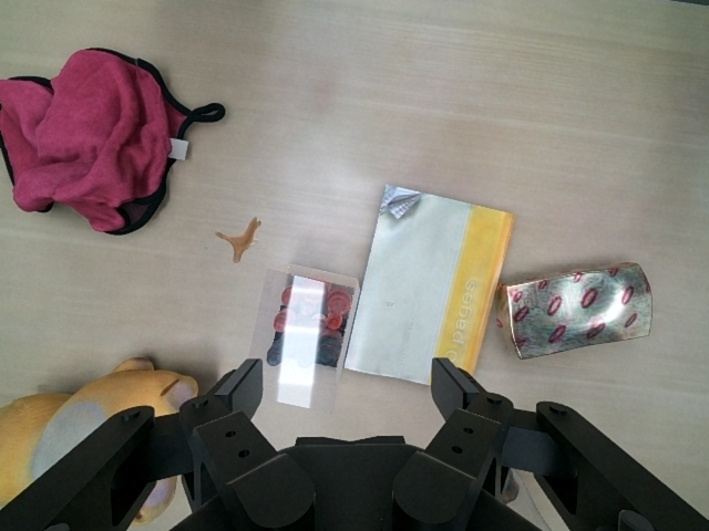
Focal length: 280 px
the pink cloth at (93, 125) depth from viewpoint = 11 in
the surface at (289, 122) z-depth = 12 in
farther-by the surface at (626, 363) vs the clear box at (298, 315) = 4 in
